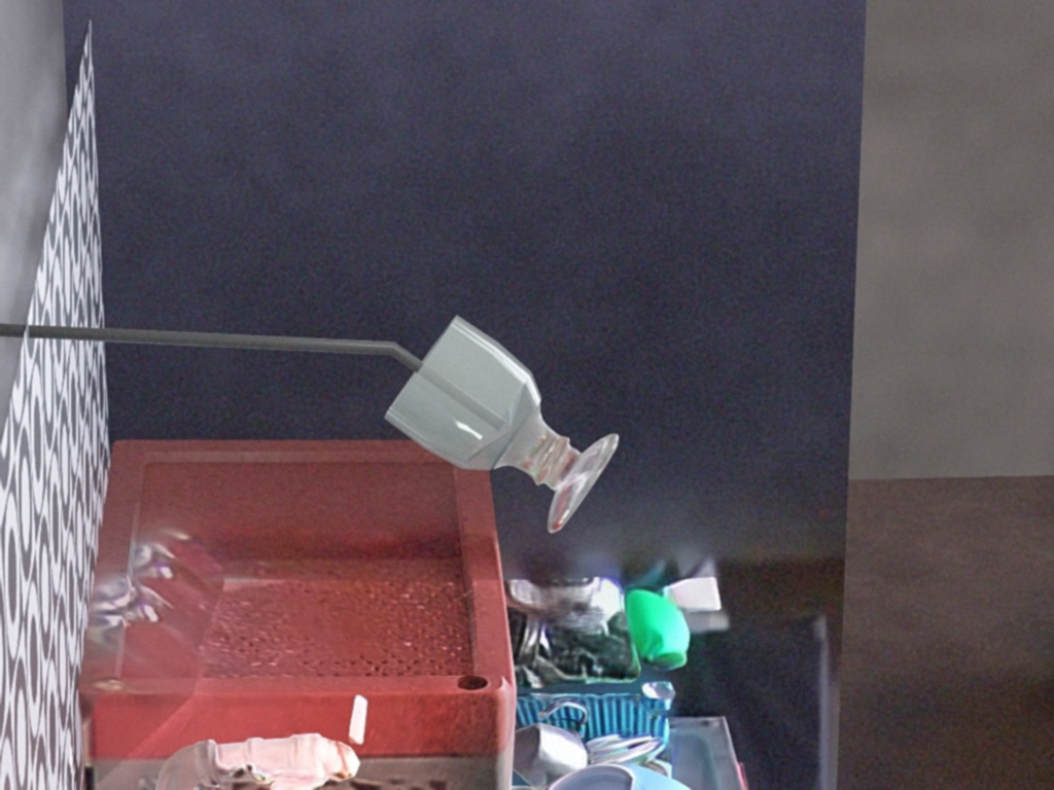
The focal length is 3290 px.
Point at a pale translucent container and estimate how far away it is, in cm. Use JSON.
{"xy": [486, 403], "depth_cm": 193.0}
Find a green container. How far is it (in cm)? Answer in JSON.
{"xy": [664, 643], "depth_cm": 263.1}
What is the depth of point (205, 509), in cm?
254.8
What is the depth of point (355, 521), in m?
2.538
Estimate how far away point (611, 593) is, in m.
2.742
